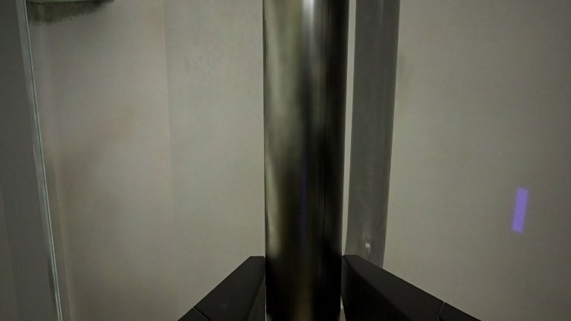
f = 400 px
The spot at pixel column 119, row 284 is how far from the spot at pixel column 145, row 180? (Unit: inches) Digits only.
12.3

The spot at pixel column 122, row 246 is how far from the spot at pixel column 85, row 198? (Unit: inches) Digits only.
6.2

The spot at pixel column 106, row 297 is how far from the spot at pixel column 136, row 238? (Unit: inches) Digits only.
8.4

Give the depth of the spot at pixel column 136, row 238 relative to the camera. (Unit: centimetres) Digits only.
102.7

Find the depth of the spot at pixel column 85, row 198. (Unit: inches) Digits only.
41.1

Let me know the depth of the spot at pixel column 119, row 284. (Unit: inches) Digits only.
42.2

